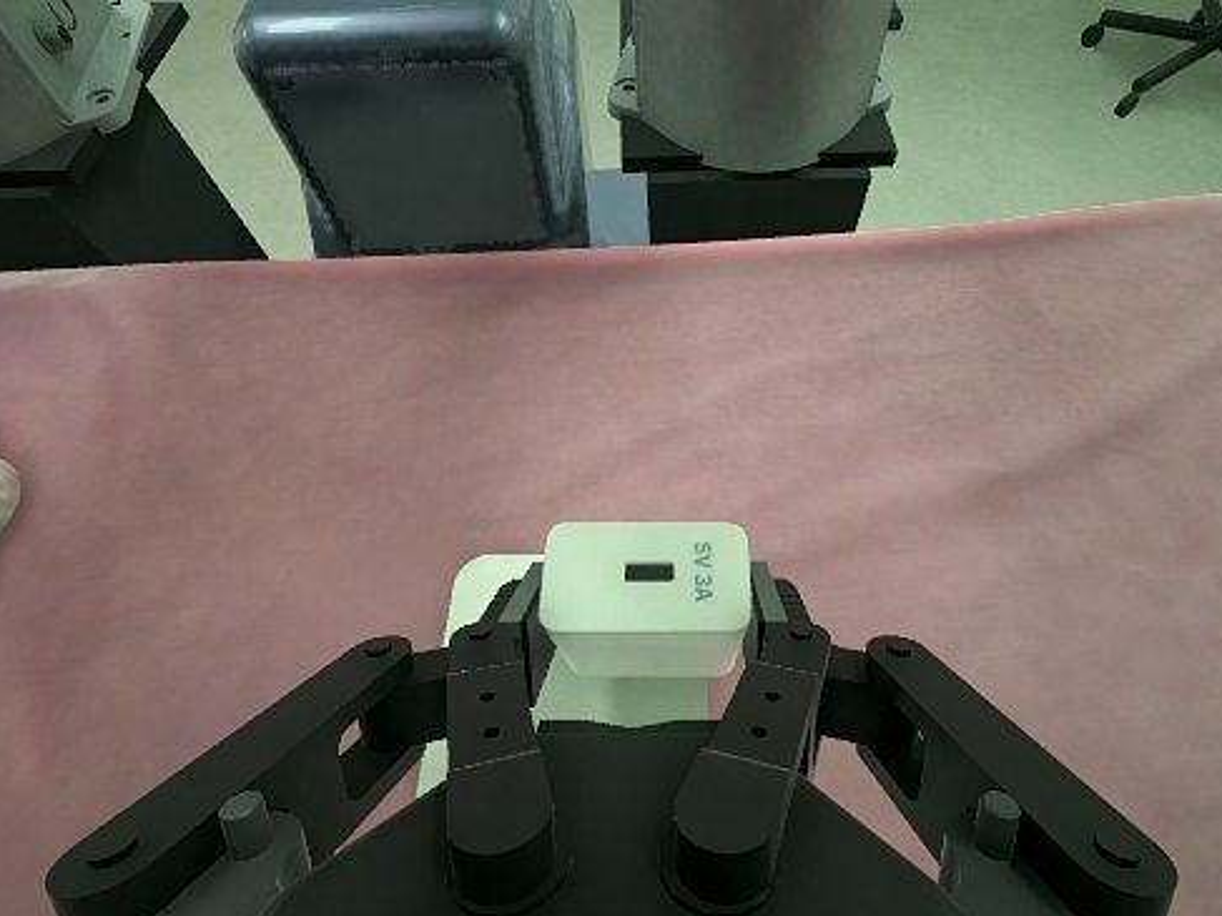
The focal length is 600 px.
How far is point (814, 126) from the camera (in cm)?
35.8
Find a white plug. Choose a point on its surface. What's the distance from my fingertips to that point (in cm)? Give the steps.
Where the fingertips would meet: at (649, 599), depth ≈ 16.7 cm
White plug: at (638, 596), depth ≈ 14.3 cm
Forward = object depth - fingertip depth = 14.3 - 16.7 = -2.4 cm
Right of the fingertips ≈ -0.2 cm
Down from the fingertips ≈ -0.4 cm
Straight-line distance = sqrt(forward^2 + right^2 + down^2) = sqrt((-2.4)^2 + (-0.2)^2 + (-0.4)^2) = 2.4 cm
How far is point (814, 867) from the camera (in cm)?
7.3
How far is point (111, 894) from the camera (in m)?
0.070
